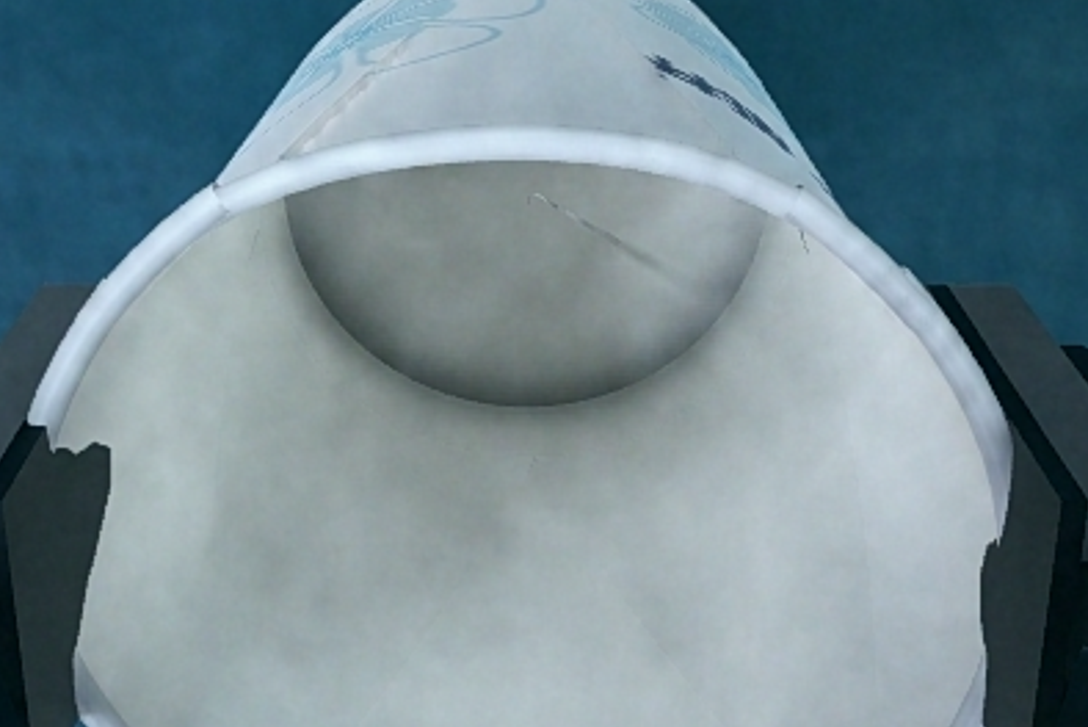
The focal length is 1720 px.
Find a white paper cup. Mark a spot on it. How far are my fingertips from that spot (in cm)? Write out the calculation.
Where the fingertips would meet: pixel (526, 403), depth ≈ 13.6 cm
White paper cup: pixel (669, 429), depth ≈ 18.1 cm
Ahead = object depth − fingertip depth = 18.1 − 13.6 = 4.5 cm
Right of the fingertips ≈ 1.5 cm
Down from the fingertips ≈ 0.7 cm
Total distance = √(ahead² + right² + down²) = √(4.5² + 1.5² + 0.7²) = 4.8 cm
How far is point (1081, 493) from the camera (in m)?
0.100
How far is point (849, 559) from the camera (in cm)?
14.1
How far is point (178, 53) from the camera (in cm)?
24.0
